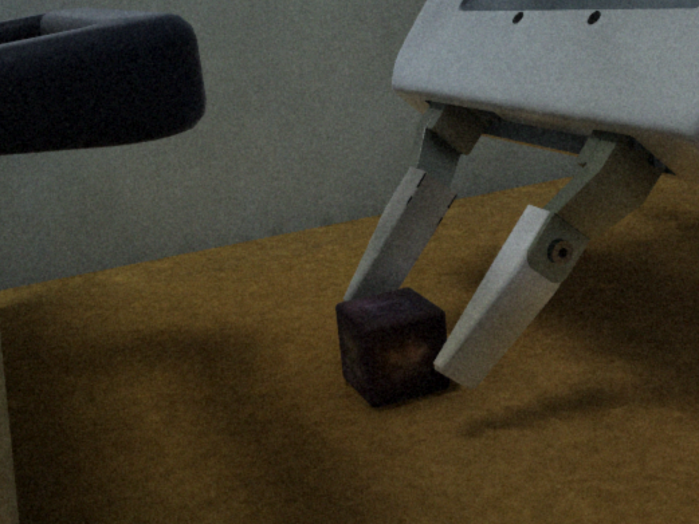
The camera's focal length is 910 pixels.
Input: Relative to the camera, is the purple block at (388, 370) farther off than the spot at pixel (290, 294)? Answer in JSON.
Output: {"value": false}
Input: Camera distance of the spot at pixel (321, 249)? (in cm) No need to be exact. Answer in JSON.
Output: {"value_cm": 52}
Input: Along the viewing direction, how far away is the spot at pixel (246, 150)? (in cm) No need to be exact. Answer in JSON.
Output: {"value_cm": 53}
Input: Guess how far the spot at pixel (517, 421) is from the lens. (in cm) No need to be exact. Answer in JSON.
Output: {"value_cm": 31}
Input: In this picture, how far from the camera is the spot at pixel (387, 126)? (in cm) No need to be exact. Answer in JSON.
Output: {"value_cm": 56}
